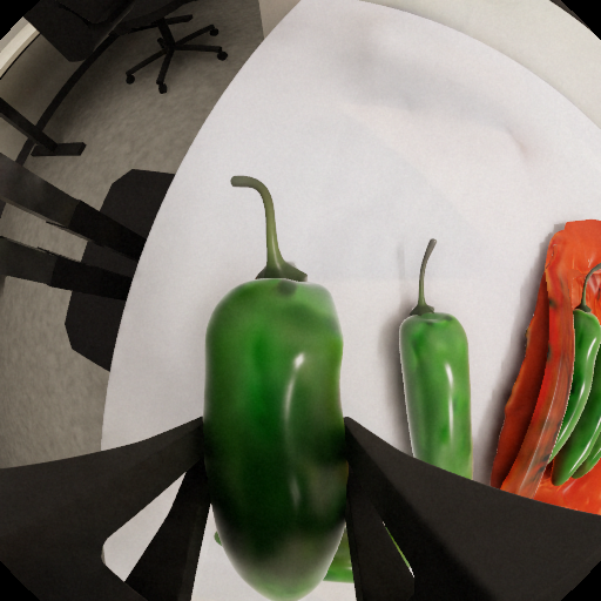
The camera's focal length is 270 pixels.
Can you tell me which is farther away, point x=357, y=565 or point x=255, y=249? Of point x=357, y=565 and point x=255, y=249, the one sitting further away is point x=255, y=249.
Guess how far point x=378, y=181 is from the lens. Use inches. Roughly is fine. Seen from the camera, point x=378, y=181 lies at a depth of 6 inches.
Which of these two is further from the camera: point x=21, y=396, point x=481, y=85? Looking at point x=21, y=396 and point x=481, y=85, the one further back is point x=21, y=396.
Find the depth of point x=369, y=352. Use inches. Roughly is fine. As far as I can tell, point x=369, y=352 is 6 inches from the camera.
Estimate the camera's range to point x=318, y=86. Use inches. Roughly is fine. Point x=318, y=86 appears at a camera distance of 7 inches.
